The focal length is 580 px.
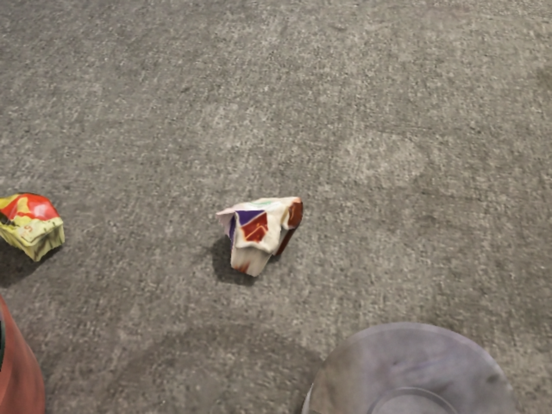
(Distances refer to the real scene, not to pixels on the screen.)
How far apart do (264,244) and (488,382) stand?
186 millimetres

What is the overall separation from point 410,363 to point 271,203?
0.18m

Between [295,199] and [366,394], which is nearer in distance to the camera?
[366,394]

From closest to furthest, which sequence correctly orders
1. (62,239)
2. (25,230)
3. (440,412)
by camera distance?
(440,412) → (25,230) → (62,239)

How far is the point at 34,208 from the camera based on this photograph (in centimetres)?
48.8

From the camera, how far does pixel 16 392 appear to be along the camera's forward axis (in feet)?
1.14

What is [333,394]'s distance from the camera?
0.36m

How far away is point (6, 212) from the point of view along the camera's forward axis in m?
0.48

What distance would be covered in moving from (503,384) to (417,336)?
5.8 cm

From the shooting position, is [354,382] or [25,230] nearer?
[354,382]

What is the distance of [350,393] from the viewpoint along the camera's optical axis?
1.191ft

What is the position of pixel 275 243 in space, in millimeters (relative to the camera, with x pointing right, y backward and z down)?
(0, -457, 29)

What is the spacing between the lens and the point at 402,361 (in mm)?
379

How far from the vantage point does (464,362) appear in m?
0.37

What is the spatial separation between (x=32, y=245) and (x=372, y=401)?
28.8cm

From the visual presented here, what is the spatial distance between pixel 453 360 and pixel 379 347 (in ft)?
0.15

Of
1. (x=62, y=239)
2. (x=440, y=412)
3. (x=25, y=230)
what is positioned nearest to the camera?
(x=440, y=412)

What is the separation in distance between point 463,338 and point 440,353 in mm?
18

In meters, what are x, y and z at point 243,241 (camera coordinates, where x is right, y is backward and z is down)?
(-0.025, -0.456, 0.028)

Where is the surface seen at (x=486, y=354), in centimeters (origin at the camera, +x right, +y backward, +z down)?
(13.4, -37.1, 9.4)

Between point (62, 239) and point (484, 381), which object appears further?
point (62, 239)

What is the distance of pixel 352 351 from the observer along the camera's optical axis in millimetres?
373

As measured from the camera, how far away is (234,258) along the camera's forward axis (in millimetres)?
464
